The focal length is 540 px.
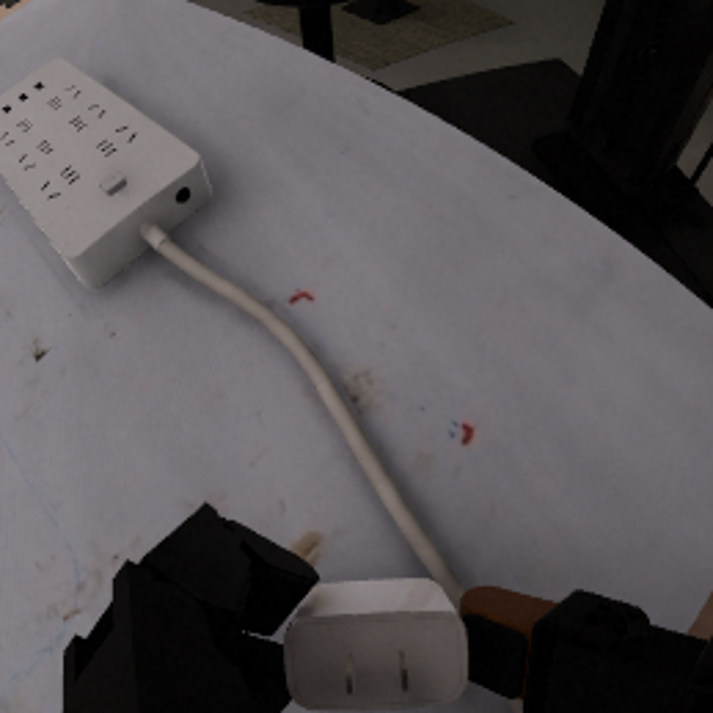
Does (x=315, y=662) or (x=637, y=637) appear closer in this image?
(x=637, y=637)

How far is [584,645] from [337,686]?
63mm

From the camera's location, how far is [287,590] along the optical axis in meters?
0.133

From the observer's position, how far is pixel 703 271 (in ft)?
1.864

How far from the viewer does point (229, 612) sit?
0.089 m

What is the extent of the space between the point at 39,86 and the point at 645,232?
65.5 centimetres

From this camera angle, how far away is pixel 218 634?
9.3 cm

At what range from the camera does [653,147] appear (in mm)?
498

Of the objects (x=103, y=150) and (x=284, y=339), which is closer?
(x=284, y=339)

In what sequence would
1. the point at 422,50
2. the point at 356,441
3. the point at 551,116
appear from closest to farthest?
1. the point at 356,441
2. the point at 551,116
3. the point at 422,50

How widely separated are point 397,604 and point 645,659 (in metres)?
0.066

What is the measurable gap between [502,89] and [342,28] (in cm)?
103.5

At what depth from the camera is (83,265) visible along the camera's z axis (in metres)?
0.237

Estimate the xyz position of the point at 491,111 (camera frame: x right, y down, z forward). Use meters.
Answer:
(0.187, -0.352, 0.698)

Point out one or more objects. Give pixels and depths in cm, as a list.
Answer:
- white usb wall charger [367, 620]: 12.4 cm
- white power strip [39, 133]: 27.8 cm

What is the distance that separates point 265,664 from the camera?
0.135 m

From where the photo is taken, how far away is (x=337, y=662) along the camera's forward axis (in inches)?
4.77

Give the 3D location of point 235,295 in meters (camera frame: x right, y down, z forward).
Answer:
(-0.055, -0.027, 0.238)
